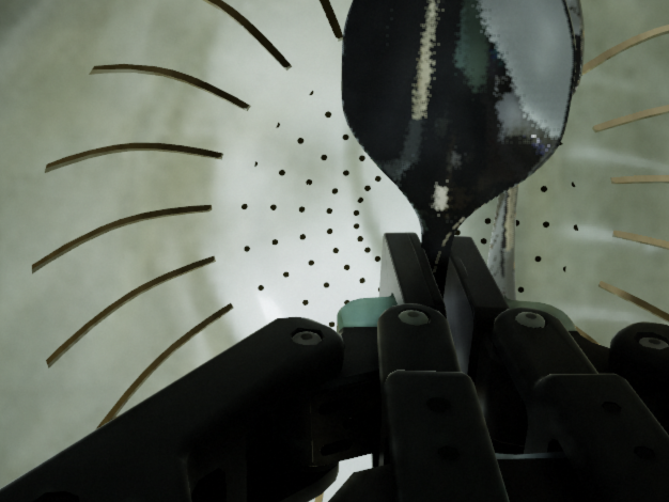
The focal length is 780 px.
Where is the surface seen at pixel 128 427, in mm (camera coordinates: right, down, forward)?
(-26, 22, 98)

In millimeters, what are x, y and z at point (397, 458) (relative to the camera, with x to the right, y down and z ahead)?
(7, 24, 91)

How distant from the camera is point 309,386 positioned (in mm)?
116

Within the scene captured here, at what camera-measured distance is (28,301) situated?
0.21 meters

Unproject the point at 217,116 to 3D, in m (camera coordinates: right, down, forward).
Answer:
(-0.038, -0.044, 0.256)

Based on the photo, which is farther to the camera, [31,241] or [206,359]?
[206,359]

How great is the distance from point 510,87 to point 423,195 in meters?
0.03

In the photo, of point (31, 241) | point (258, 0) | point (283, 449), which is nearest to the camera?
point (283, 449)

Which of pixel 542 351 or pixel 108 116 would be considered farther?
pixel 108 116

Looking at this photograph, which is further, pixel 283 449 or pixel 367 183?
pixel 367 183

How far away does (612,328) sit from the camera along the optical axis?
0.904ft

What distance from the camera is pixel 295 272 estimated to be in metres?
0.29

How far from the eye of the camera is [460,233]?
0.946ft

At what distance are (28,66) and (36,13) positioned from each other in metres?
0.02

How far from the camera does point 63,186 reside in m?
0.21

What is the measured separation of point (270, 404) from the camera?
0.364 ft

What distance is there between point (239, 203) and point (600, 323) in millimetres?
135

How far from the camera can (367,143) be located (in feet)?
0.49

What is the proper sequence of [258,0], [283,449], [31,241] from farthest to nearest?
1. [258,0]
2. [31,241]
3. [283,449]

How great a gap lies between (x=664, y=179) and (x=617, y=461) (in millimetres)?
220

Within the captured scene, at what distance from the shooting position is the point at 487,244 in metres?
0.29

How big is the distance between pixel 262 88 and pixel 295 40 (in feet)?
0.07

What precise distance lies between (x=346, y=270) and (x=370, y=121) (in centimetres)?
15.0
